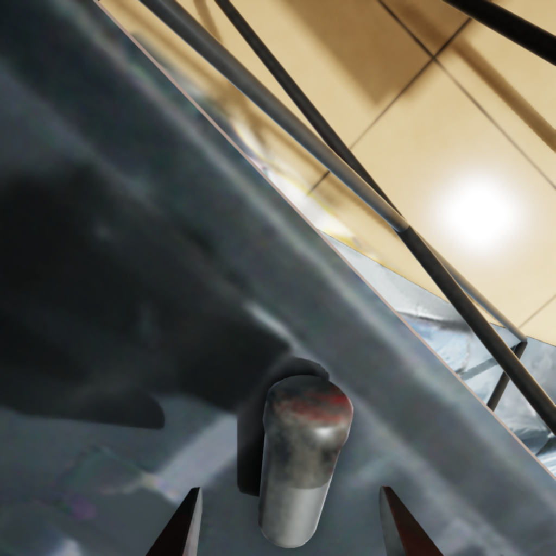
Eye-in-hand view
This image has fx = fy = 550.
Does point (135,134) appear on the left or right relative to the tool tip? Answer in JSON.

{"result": "left"}

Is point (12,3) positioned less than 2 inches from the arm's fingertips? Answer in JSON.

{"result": false}

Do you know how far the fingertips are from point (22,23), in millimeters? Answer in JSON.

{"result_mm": 105}

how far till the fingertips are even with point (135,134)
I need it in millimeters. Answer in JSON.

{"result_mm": 18}

